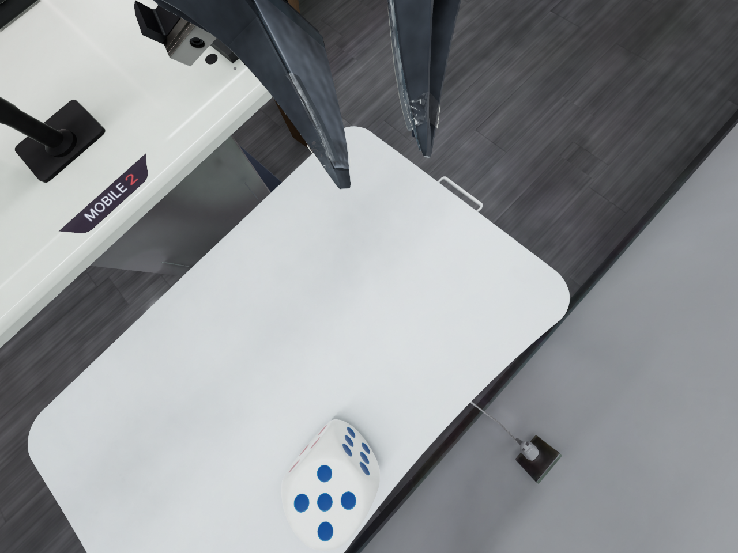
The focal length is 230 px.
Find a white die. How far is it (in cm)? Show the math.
Location: (329, 470)
Opposite edges: (295, 459), (366, 515)
Apparent size = √((366 - 295)² + (515 - 459)²) = 90 px
Actual size ≈ 9.5 cm
Distance = focal length × actual size / apparent size = 230 × 9.5 / 90 = 24.3 cm
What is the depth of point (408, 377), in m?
0.32
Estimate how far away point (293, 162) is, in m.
1.16
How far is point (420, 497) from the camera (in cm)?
76.7
